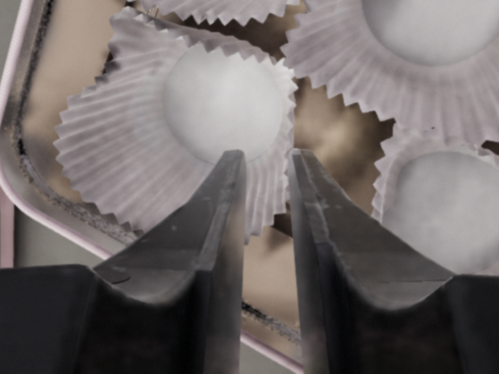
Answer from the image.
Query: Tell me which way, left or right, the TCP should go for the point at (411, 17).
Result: right
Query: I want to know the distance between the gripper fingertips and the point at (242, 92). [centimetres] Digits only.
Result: 5.0
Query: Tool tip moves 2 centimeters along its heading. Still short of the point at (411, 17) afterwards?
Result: yes
